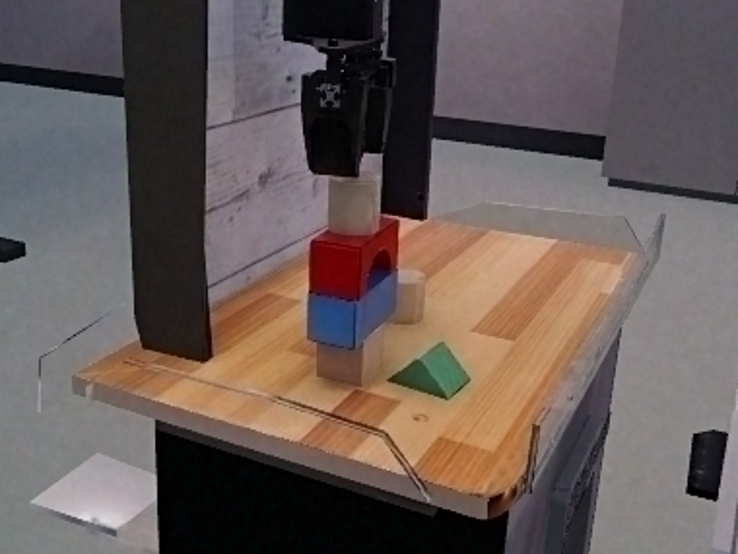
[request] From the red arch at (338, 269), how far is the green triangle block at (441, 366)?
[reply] 87 millimeters
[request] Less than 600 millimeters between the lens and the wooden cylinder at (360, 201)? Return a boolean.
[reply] true
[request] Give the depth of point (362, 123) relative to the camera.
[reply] 425 millimeters
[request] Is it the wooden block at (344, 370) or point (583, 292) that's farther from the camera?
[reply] point (583, 292)
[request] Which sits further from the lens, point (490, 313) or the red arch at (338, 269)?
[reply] point (490, 313)
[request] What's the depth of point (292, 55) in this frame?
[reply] 629 millimeters
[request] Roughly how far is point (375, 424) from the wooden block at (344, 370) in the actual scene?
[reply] 48 millimeters
